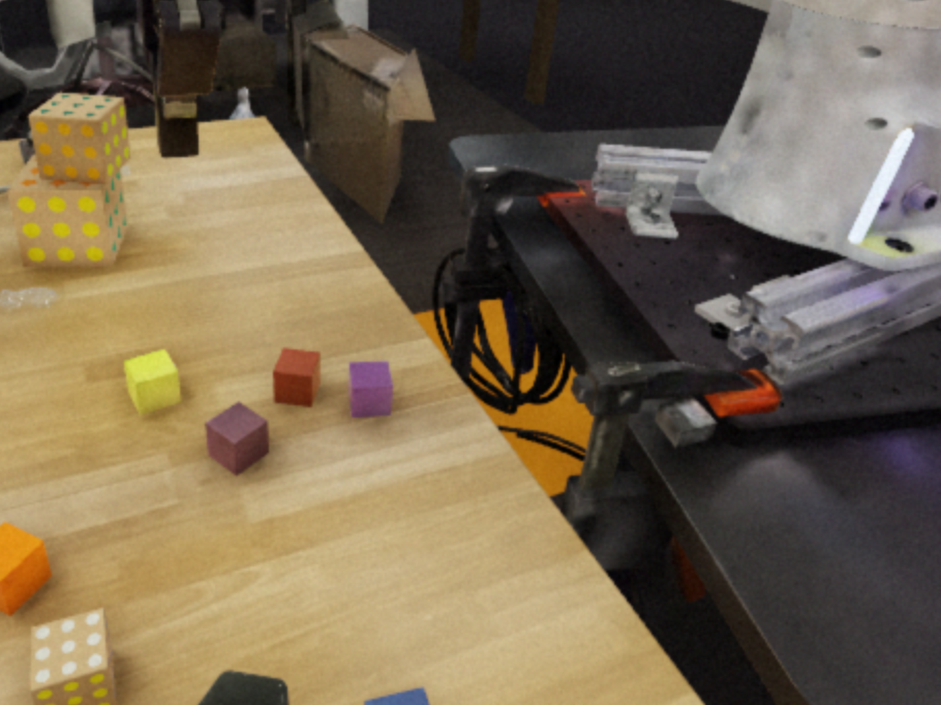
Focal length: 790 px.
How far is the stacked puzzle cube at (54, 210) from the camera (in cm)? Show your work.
True size: about 9.3 cm
Endpoints: (10, 210), (126, 210)
Apparent size = 126 - 10 = 116 px
Depth = focal length * true size / apparent size = 790 * 9.3 / 116 = 63.3 cm
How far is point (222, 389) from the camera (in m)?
0.51
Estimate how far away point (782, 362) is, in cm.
44.7
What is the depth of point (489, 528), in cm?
42.7
